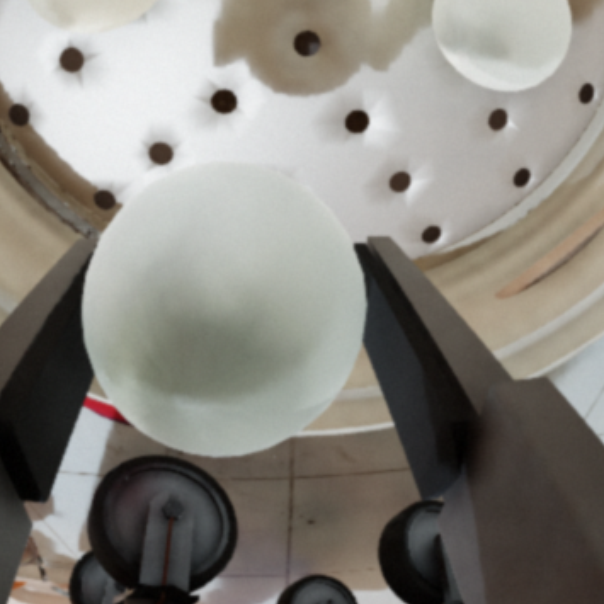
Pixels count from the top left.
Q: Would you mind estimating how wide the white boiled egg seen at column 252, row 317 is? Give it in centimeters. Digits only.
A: 3.5
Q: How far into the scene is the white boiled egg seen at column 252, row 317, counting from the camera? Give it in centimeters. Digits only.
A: 4.7
